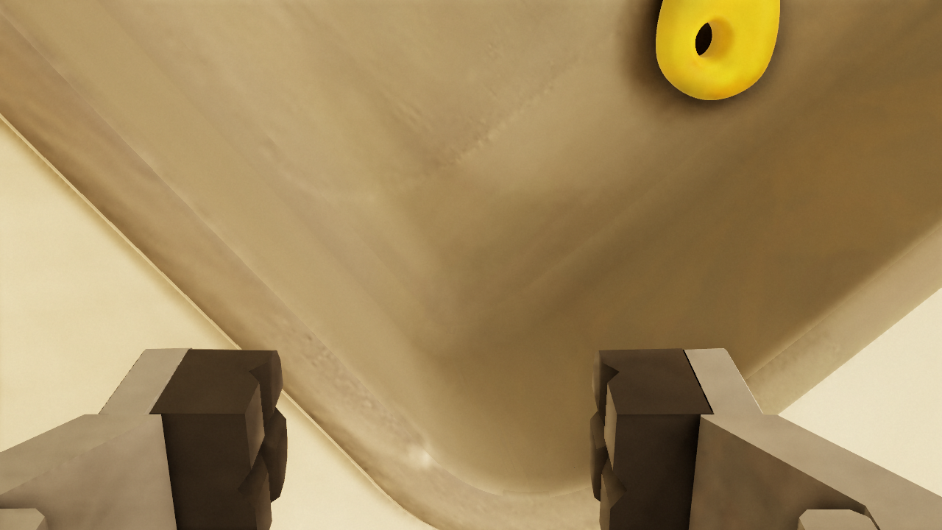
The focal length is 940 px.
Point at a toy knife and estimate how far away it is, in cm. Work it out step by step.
Location: (755, 29)
Edge pixels: (655, 50), (773, 50)
Apparent span = 773 − 655 = 118 px
Real span ≈ 2.7 cm
Distance from the camera = focal length × real span ÷ apparent span = 940 × 2.7 ÷ 118 = 21.5 cm
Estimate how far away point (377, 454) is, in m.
0.166
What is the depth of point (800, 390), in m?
0.176
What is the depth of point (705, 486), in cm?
9.3
